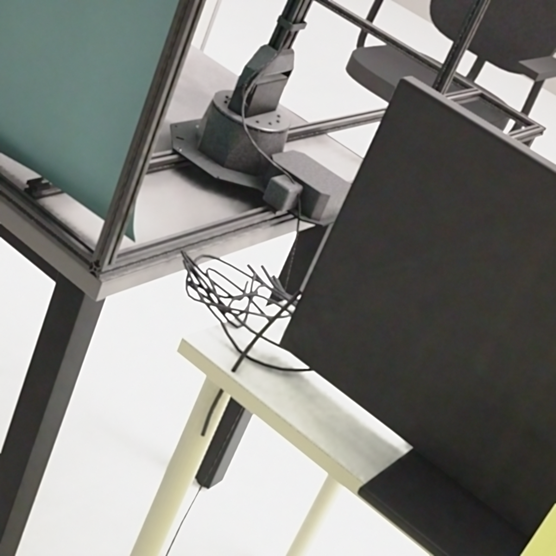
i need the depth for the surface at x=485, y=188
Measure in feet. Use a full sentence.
The image puts the surface at x=485, y=188 at a depth of 3.7 feet.

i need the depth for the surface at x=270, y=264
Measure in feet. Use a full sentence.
The image puts the surface at x=270, y=264 at a depth of 10.0 feet.

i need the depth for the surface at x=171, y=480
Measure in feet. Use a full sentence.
The image puts the surface at x=171, y=480 at a depth of 4.6 feet.

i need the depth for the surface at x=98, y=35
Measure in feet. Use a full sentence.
The image puts the surface at x=98, y=35 at a depth of 4.1 feet.

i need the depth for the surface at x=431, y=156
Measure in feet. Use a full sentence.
The image puts the surface at x=431, y=156 at a depth of 3.8 feet.

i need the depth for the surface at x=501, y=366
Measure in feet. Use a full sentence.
The image puts the surface at x=501, y=366 at a depth of 3.8 feet.

